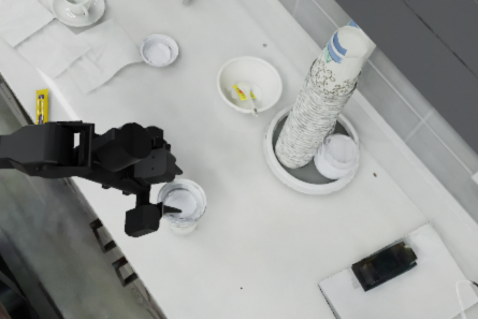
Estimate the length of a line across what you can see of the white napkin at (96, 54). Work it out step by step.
Real span ≈ 16.3 cm
Edge pixels: (68, 71), (128, 37)
Span in pixels = √((128 - 68)² + (71 - 37)²) = 69 px
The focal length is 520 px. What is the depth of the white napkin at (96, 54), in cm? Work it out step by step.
Distance = focal length · real span / span in pixels = 520 · 16.3 / 69 = 122.8 cm
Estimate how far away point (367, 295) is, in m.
1.105
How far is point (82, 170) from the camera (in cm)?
74.3
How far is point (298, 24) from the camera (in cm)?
125.7
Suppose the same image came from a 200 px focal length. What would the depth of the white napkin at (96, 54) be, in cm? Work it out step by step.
Distance = focal length · real span / span in pixels = 200 · 16.3 / 69 = 47.2 cm
